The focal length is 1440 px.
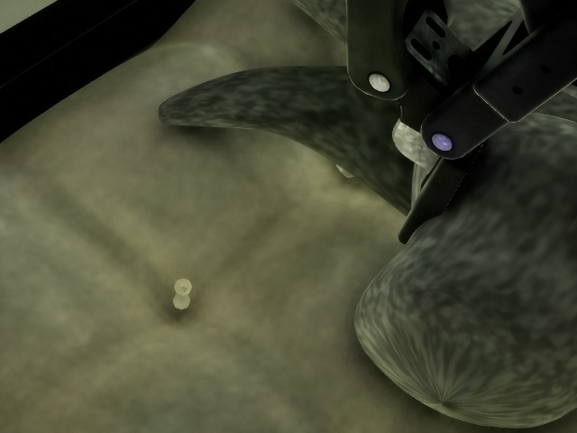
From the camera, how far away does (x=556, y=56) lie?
10.84 inches

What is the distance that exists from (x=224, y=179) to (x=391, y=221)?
46mm

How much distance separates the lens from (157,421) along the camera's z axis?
336mm

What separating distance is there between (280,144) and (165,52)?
0.154ft

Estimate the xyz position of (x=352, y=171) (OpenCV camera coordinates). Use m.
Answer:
(0.017, -0.012, 0.375)

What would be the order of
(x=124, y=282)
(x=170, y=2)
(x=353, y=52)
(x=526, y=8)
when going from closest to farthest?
(x=526, y=8) < (x=353, y=52) < (x=124, y=282) < (x=170, y=2)

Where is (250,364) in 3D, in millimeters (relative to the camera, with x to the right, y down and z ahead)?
(-10, 37, 358)

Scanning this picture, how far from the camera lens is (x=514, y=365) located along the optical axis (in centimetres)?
32.3

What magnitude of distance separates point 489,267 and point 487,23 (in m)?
0.08

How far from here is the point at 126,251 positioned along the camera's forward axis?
379 millimetres

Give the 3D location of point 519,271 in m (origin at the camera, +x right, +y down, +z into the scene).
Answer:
(0.051, 0.012, 0.321)

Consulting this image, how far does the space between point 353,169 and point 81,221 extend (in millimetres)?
73

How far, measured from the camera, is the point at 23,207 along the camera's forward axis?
0.38 m

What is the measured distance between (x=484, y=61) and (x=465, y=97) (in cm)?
2.5

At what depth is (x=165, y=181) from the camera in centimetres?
37.9

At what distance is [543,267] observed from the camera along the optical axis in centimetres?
32.1

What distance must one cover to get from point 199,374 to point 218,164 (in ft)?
0.20

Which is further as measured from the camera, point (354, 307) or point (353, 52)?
point (354, 307)

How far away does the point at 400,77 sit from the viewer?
0.30m

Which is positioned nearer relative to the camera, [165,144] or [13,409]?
[13,409]

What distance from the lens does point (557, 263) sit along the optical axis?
0.32 m

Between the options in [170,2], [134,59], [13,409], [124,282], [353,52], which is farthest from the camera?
[170,2]

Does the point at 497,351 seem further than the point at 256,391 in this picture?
No
